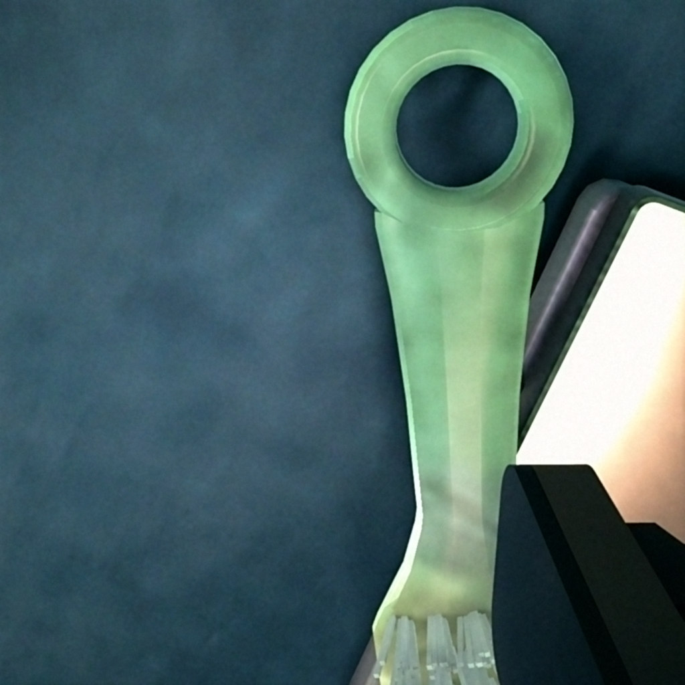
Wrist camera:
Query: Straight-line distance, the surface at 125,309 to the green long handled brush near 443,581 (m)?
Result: Close to 0.073 meters.
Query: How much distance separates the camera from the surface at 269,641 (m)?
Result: About 0.174 meters from the camera.
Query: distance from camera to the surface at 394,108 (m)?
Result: About 0.114 meters from the camera.
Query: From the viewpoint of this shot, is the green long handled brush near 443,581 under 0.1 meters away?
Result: No
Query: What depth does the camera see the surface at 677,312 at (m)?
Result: The surface at 677,312 sits about 0.130 meters away.
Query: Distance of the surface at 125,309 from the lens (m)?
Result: Roughly 0.147 meters.
